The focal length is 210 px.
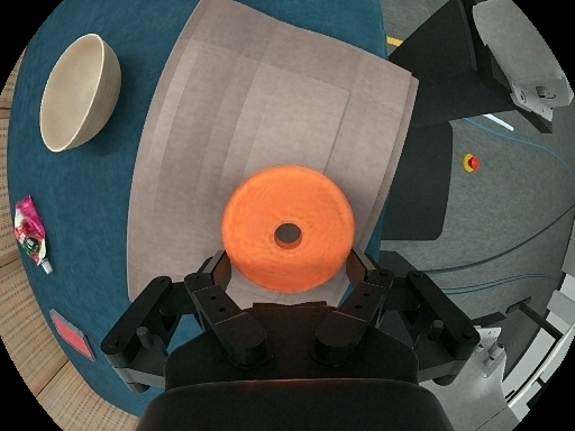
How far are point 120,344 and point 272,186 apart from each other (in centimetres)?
11.0

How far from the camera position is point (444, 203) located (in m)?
0.75

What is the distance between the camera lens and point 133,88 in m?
0.15

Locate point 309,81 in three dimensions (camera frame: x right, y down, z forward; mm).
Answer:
(18, -110, 152)

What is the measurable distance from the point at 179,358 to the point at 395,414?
62mm

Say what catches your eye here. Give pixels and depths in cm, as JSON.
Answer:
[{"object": "orange disc", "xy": [286, 198], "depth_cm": 12.7}, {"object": "red flat case", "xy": [84, 349], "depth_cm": 23.0}, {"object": "bowl", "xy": [87, 83], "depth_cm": 13.3}]

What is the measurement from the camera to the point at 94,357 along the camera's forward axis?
0.24 metres

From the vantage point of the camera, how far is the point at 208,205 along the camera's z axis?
16.9 centimetres

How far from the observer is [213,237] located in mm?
179

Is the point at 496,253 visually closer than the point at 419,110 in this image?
No

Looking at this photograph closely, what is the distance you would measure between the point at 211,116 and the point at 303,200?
0.318 ft

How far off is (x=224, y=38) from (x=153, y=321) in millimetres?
191

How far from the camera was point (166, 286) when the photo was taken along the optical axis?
9.0 cm

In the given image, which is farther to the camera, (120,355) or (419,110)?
(419,110)

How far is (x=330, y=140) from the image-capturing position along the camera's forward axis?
0.537ft

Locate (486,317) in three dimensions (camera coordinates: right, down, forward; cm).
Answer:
(34.2, 17.4, 22.4)

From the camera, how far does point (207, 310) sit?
0.225 feet
